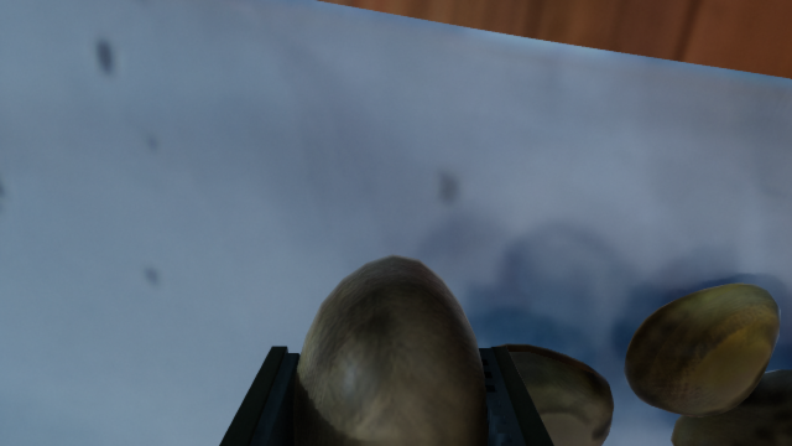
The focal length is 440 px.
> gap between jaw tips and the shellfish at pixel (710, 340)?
Approx. 9.8cm.
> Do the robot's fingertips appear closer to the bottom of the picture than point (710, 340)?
Yes.
